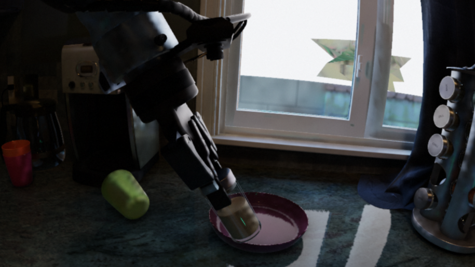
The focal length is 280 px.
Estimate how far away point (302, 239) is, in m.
0.466
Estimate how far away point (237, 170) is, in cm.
76.9
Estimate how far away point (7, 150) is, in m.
0.509
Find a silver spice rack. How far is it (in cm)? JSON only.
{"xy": [440, 226], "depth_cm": 42.9}
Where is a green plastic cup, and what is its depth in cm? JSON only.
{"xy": [113, 184], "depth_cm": 49.9}
